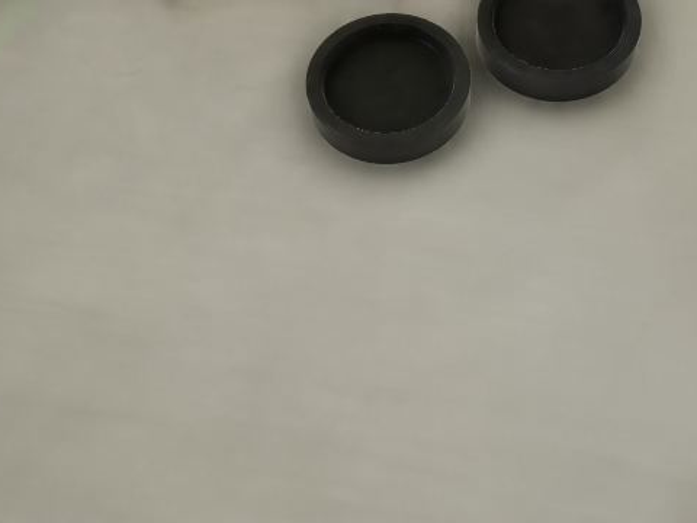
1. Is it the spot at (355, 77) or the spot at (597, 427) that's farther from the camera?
the spot at (355, 77)
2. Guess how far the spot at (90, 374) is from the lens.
about 19.3 cm
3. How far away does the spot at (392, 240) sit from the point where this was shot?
about 20.0 cm
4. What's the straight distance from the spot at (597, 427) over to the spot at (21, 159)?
about 12.1 cm
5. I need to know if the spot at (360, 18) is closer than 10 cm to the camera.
no
